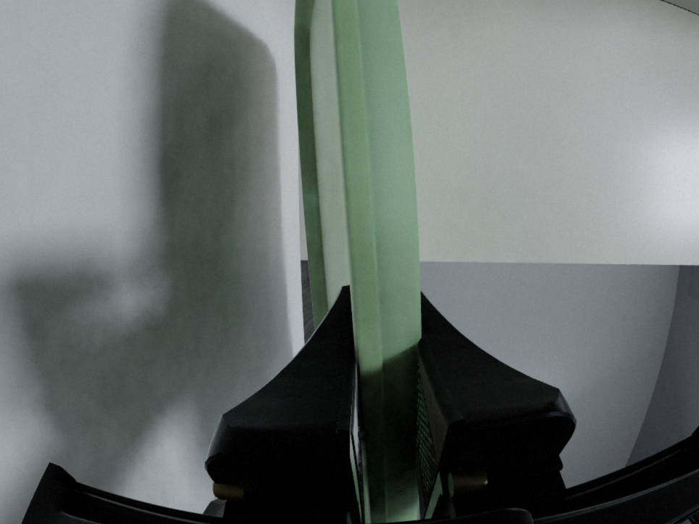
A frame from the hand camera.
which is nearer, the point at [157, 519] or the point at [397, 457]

The point at [157, 519].

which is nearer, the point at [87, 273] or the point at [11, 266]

The point at [11, 266].

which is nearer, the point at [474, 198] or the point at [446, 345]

The point at [446, 345].

